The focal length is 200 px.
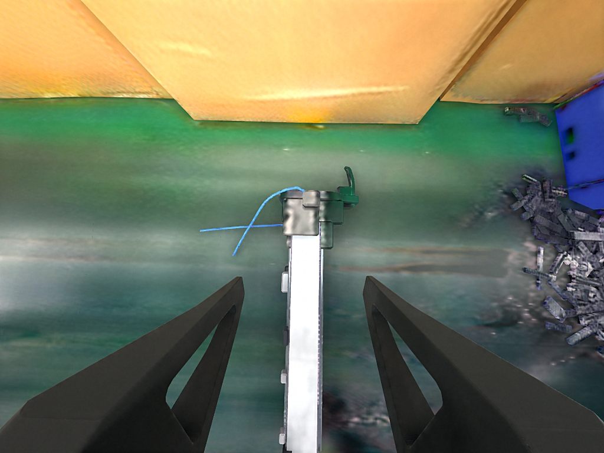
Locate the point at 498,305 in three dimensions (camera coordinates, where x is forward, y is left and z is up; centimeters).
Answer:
(22.7, -22.4, -9.0)

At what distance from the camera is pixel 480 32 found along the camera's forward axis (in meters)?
0.148

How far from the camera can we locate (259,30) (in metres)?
0.149

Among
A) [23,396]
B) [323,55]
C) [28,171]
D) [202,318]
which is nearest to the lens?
[202,318]

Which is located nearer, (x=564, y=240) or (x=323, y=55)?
(x=323, y=55)

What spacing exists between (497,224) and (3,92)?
2.008 ft

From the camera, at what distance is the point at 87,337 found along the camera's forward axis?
0.221 metres

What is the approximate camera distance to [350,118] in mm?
238

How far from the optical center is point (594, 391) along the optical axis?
0.717ft

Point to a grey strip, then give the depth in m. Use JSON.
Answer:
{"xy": [590, 237], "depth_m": 0.227}

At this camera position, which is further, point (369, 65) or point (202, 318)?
point (369, 65)

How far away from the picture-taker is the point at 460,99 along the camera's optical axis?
0.812 feet

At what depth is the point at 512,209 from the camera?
0.784 feet

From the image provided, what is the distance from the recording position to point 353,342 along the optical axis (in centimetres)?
22.2

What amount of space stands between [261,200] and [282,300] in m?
0.119

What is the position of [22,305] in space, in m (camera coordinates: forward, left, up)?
(0.225, 0.314, -0.089)

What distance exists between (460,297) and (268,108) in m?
0.306

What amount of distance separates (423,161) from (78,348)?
1.480ft

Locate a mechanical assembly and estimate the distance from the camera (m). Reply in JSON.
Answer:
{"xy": [306, 259], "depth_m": 0.183}
